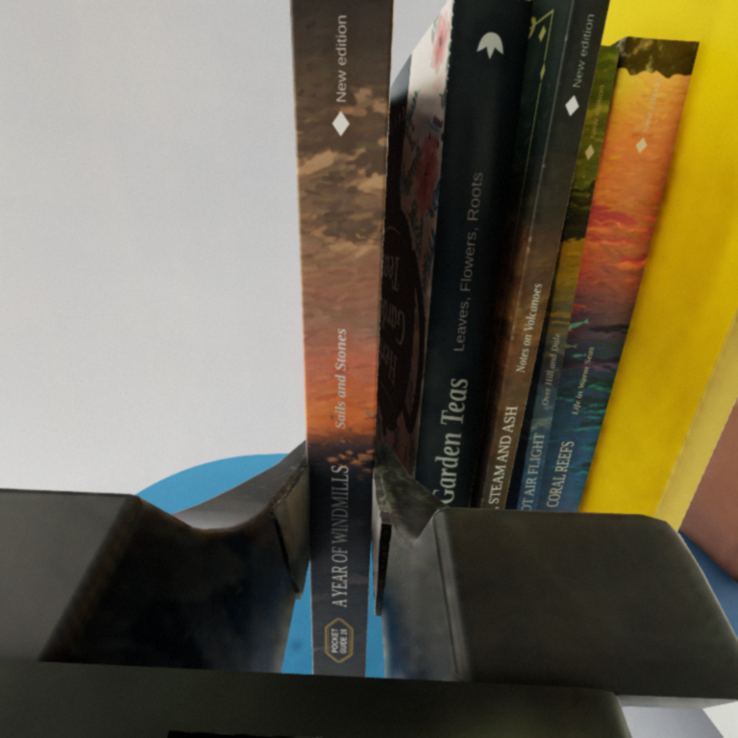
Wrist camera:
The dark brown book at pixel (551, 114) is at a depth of 10.0 centimeters.
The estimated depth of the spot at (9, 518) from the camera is 3.3 centimeters.
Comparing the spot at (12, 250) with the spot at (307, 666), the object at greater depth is the spot at (12, 250).
